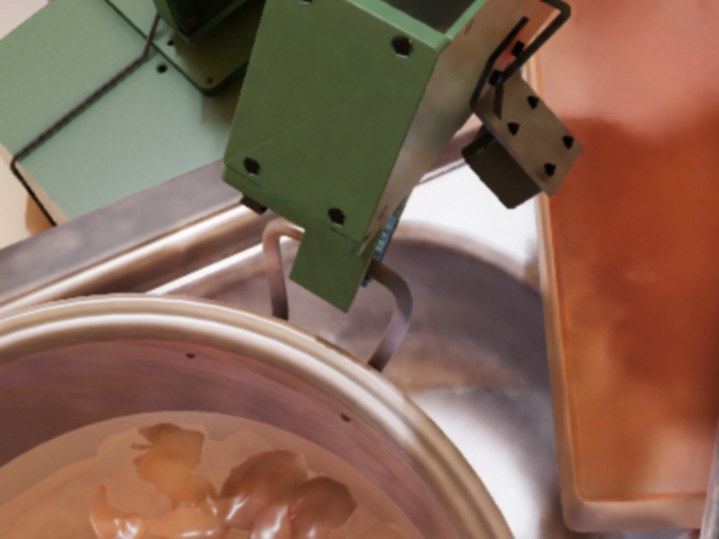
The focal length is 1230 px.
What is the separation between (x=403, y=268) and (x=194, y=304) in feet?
0.412

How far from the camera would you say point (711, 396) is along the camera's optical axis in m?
0.443

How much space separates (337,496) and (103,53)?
75.7 centimetres

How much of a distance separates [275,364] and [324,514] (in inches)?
4.09

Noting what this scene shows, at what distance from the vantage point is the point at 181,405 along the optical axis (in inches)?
21.59

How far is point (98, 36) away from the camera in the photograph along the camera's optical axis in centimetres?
119.0

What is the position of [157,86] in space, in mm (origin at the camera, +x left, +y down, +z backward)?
(193, -174, -1161)

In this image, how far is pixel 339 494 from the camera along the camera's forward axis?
1.748 ft

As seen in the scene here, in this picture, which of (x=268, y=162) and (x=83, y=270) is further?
(x=83, y=270)

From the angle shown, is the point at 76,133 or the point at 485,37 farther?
the point at 76,133

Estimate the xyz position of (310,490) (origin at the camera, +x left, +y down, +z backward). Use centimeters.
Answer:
(2.1, 9.4, -53.4)

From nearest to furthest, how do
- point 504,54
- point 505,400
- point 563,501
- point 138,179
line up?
1. point 504,54
2. point 563,501
3. point 505,400
4. point 138,179

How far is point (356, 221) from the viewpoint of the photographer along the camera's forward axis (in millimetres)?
308

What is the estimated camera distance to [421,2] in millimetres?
277

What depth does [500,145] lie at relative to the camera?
35.9 centimetres

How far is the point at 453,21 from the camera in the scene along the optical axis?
0.275 meters

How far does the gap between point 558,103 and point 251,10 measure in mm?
734
